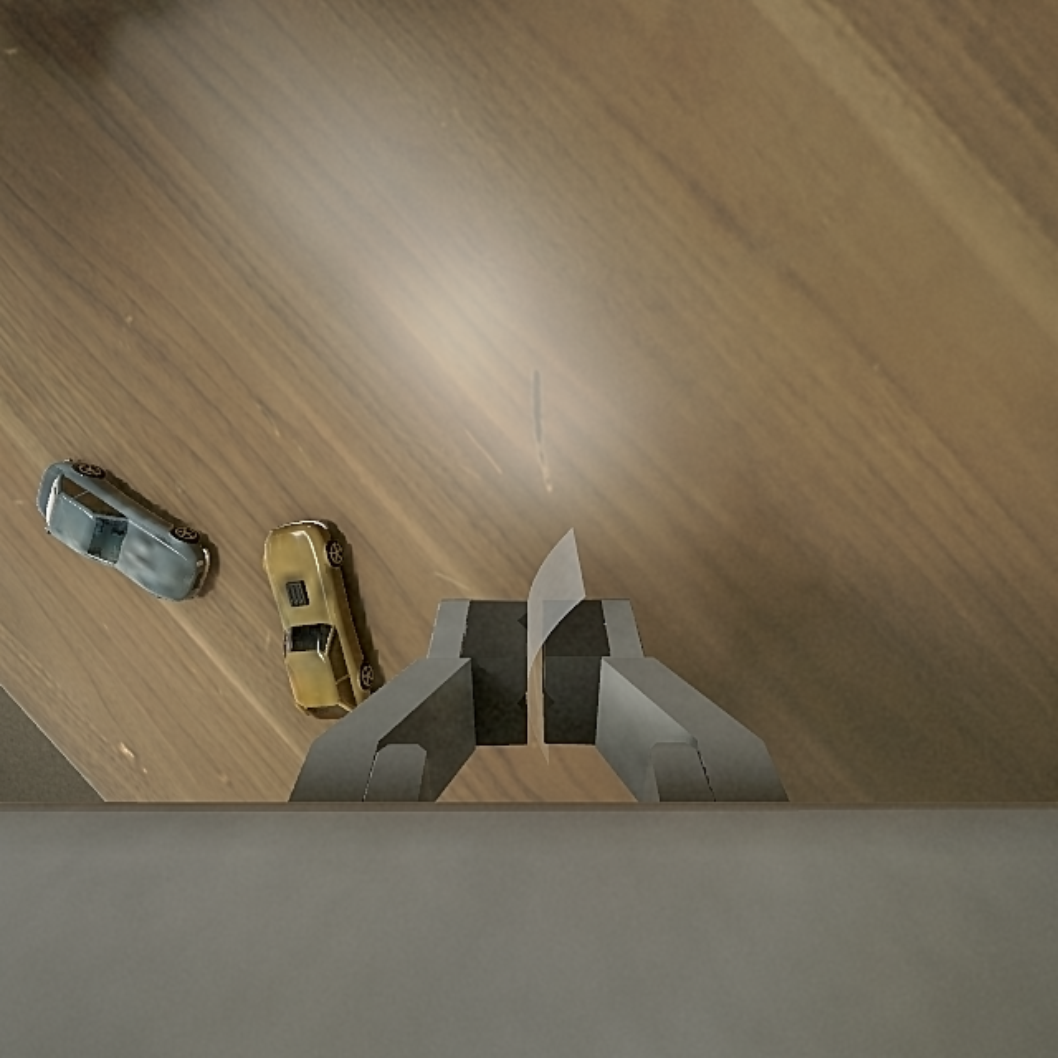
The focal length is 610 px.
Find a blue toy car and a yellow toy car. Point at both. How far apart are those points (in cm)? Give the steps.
Blue toy car: pixel (133, 533), depth ≈ 22.7 cm
Yellow toy car: pixel (313, 577), depth ≈ 21.3 cm
Difference across the image ≈ 7.4 cm
Depth difference = 22.7 - 21.3 = 1.4 cm
Distance = √(difference across the image² + depth difference²) = √(7.4² + 1.4²) = 7.5 cm
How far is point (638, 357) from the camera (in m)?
0.182
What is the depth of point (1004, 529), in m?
0.168
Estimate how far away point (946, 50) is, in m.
0.148
